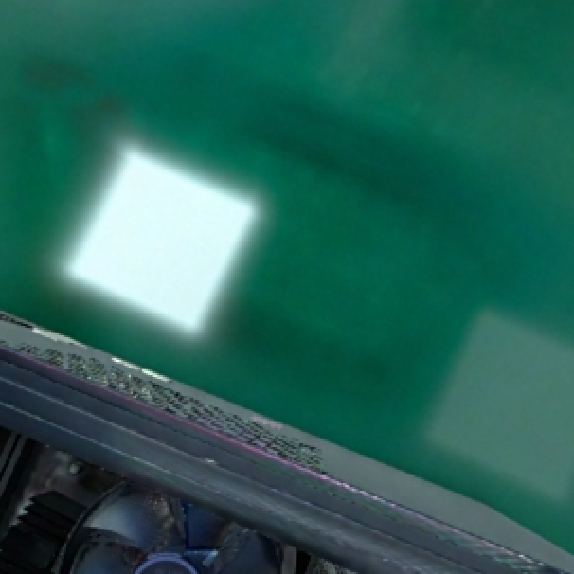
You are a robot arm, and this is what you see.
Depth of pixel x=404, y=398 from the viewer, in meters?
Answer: It's about 0.270 m away.
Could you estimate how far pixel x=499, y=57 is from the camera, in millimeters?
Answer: Looks like 321 mm.
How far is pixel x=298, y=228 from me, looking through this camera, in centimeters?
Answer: I'd estimate 29.9 cm.
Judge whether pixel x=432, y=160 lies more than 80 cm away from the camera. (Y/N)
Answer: N
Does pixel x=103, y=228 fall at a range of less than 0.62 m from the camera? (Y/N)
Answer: Y
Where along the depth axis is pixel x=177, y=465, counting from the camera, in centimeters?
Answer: Around 10.3 cm.
